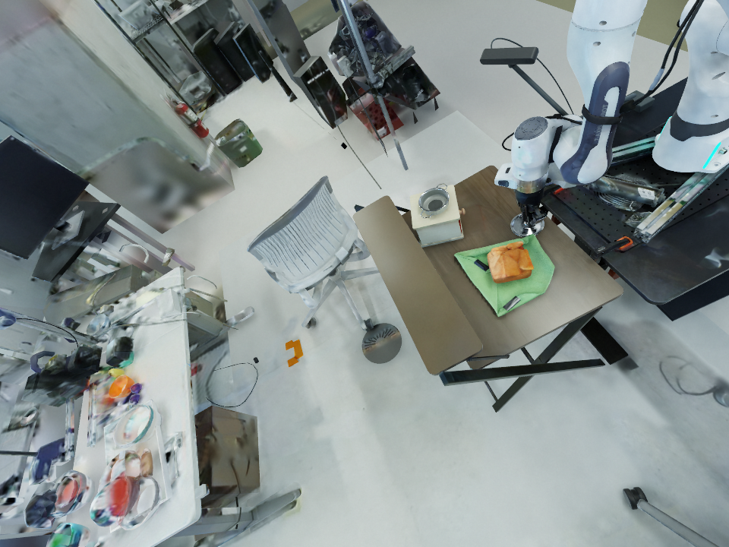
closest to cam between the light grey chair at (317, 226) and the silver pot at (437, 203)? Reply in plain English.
The silver pot is closer.
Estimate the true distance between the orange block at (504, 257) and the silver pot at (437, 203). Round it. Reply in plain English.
About 0.28 m apart.
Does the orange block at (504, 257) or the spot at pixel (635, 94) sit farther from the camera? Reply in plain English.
I think the spot at pixel (635, 94).
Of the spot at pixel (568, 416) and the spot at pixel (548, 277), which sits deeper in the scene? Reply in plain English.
The spot at pixel (568, 416).
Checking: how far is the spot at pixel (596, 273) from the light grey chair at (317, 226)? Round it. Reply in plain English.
Roughly 1.00 m in a straight line.
